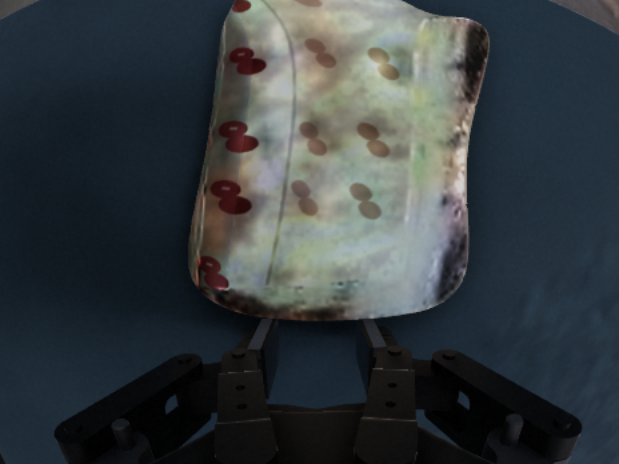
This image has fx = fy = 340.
Checking: how far is the spot at pixel 228,210 from my camera right now, in mm? Number only.
149
Please report the distance between the lens and the spot at pixel 74,163. (Unit: mm) Number only.
163
From the camera, how far is the spot at pixel 340,371, in mm? Number only.
171
Give me the range from the camera to the spot at pixel 74,28. (Unit: mm) Number only.
155
If I'm looking through this camera, how far away is the spot at pixel 578,251, in mm? Number only.
162
Find the depth of the spot at pixel 247,167. (Unit: mm) Number only.
146
Would you say the spot at pixel 498,279 lies more than 310 mm from where the camera is? Write 1 for yes and 0 for no.
0
I'm wondering how far the spot at pixel 578,251 is from the spot at pixel 228,210. (Unit: mm) Number only.
204
